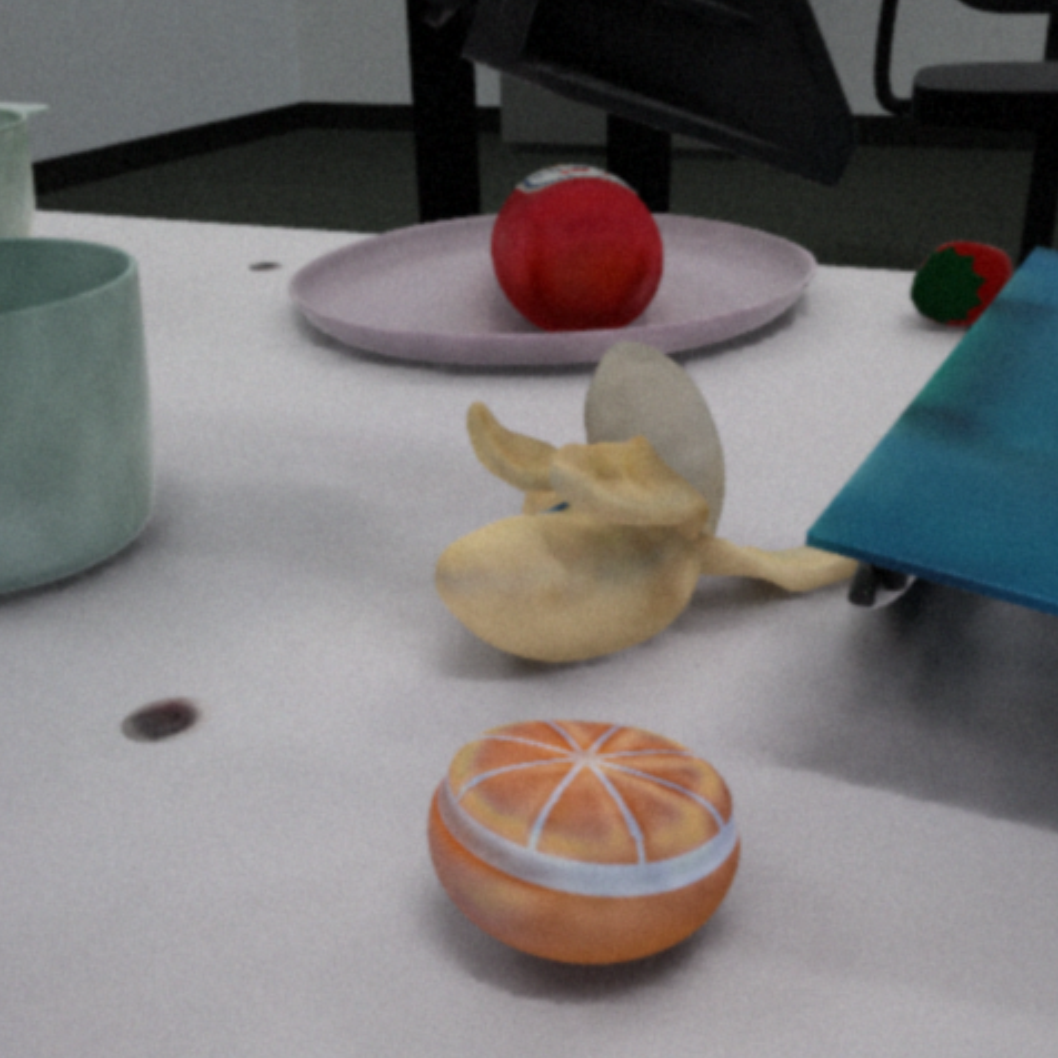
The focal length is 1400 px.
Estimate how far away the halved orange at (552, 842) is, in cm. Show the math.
Physical size ≈ 5.9 cm
Endpoints: (428, 842), (739, 842)
Size in the image = 739 - 428 = 311 px
Distance = focal length * physical size / size in the image = 1400 * 5.9 / 311 = 26.6 cm
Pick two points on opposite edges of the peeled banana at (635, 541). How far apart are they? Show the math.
Physical size ≈ 7.4 cm
Endpoints: (588, 391), (663, 628)
Size in the image = sqrt((663 - 588)^2 + (628 - 391)^2) = 249 px
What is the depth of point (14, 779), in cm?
34.3
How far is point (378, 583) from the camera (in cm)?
43.5
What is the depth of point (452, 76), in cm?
185.1
